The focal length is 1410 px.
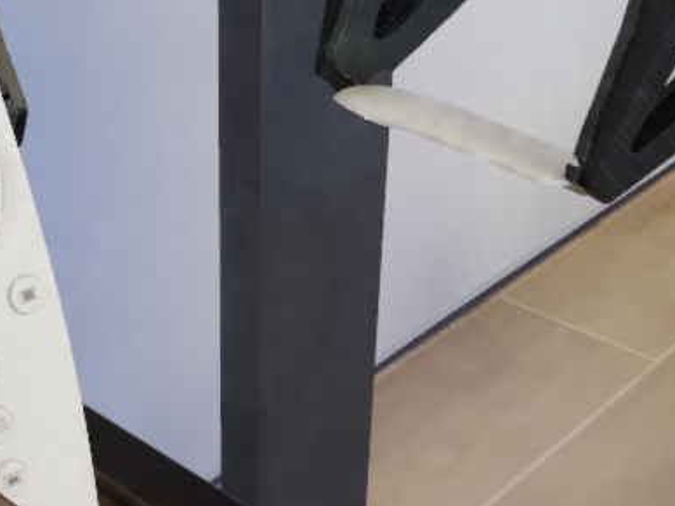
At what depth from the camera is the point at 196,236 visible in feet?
3.847

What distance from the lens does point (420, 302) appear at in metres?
1.490

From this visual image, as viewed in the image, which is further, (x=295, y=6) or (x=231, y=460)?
(x=231, y=460)

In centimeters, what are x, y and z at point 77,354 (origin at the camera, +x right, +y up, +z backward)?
(-20.5, -8.0, -109.6)

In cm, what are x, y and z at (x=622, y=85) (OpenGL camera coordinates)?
(5.1, 3.0, -26.0)

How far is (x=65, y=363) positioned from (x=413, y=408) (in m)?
1.195

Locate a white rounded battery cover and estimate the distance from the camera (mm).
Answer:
(434, 118), 292 mm

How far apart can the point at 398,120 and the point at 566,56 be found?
1329 millimetres

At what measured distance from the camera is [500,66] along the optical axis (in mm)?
1485

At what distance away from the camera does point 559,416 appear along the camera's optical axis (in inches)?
56.66

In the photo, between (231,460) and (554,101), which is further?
(554,101)

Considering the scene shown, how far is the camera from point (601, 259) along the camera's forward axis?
1725mm

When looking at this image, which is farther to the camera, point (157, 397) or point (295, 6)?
point (157, 397)

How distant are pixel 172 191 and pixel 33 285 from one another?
2.904ft

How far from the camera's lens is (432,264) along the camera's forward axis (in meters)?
1.488

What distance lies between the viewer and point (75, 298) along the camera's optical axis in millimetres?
1078

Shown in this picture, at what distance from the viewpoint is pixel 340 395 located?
0.641 meters

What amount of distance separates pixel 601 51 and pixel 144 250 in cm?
72.6
